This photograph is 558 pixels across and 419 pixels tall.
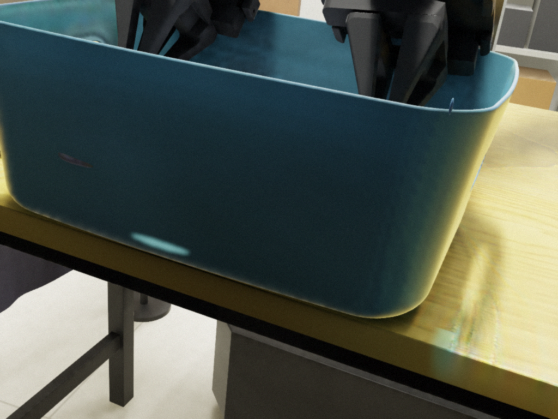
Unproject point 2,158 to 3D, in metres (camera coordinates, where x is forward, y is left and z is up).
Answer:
(0.377, 0.170, 0.031)

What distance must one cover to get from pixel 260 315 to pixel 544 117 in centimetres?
57.0

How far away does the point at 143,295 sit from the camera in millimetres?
1562

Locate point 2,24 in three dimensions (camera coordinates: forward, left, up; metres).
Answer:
(0.328, 0.147, 0.099)

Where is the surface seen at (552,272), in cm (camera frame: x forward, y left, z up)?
(39.1, -17.4, -4.0)

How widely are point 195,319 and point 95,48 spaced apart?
4.287 ft

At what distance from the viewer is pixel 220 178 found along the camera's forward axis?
1.008ft

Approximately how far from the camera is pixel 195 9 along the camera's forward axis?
41.5cm

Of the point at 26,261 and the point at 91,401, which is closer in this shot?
the point at 26,261

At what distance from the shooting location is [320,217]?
29.4 cm

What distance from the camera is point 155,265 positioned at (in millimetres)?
362

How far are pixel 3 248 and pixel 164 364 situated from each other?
1.782 ft

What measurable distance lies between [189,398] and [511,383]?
3.592 ft

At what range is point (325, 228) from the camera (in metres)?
0.30

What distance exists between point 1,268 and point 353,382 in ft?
1.98

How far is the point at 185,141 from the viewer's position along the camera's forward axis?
0.31 meters

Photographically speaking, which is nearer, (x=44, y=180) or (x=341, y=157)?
(x=341, y=157)

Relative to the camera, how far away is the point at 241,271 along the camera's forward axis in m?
0.33

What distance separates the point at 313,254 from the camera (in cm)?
30.4

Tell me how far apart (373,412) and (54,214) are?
82.3 centimetres

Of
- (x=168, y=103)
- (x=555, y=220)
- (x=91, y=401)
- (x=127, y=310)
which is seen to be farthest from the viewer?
(x=91, y=401)

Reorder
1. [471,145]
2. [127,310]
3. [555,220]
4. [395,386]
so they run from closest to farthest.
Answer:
[471,145]
[555,220]
[395,386]
[127,310]

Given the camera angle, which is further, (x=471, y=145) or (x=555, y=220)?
(x=555, y=220)
